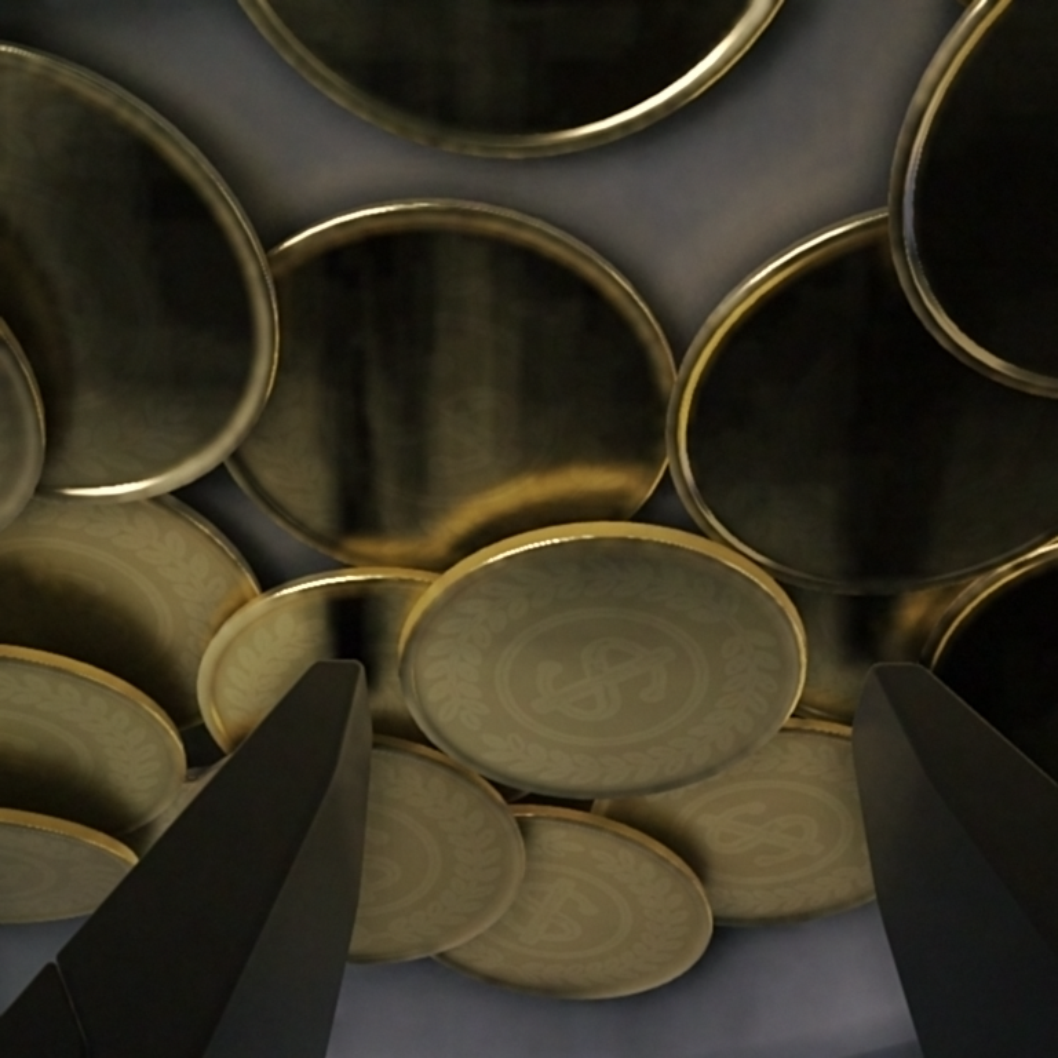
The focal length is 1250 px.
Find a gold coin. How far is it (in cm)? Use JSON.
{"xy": [660, 677], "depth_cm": 10.3}
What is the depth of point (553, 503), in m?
0.095
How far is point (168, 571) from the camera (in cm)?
10.1
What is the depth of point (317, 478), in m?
0.094
